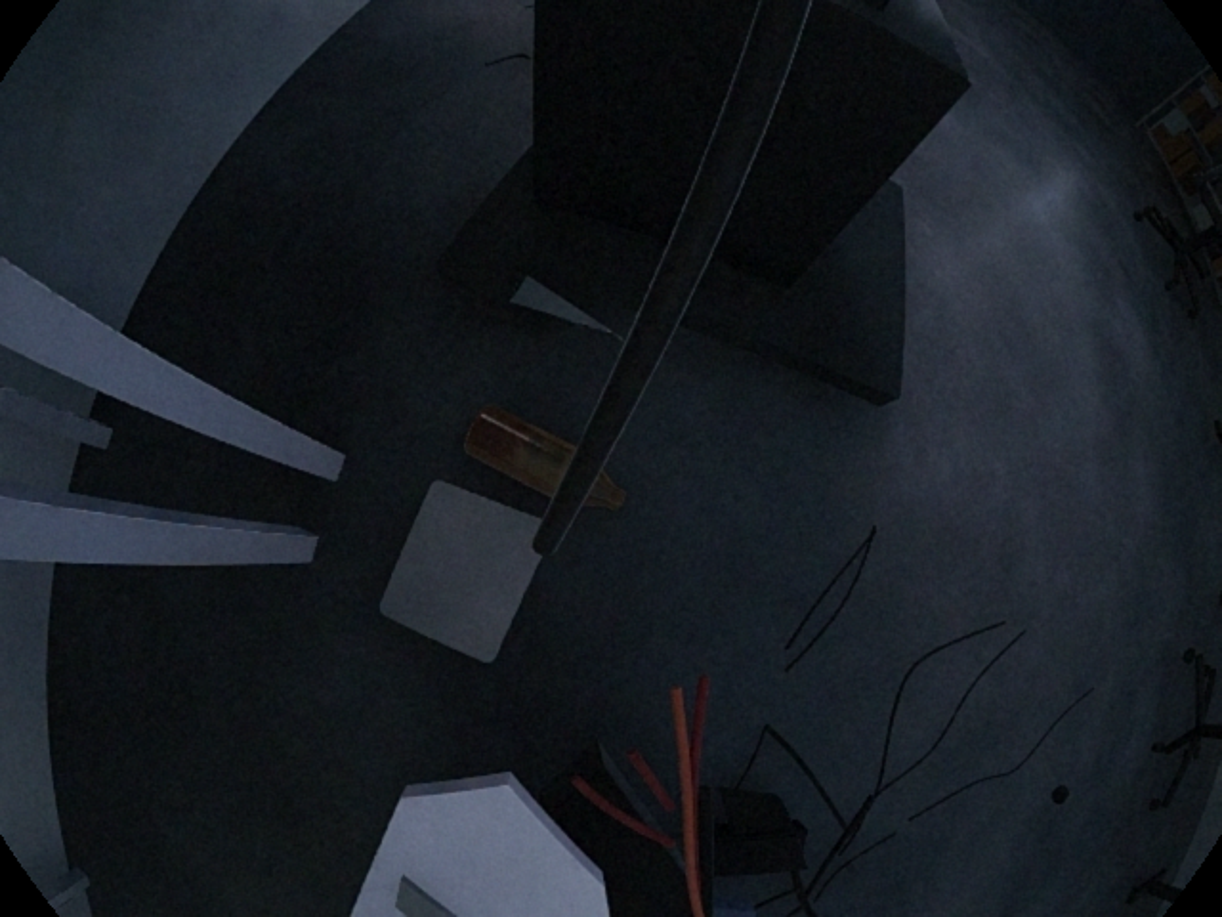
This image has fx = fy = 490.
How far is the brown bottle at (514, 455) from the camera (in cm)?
60.6
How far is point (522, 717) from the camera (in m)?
0.590
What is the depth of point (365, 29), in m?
0.786
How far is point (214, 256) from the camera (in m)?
0.645
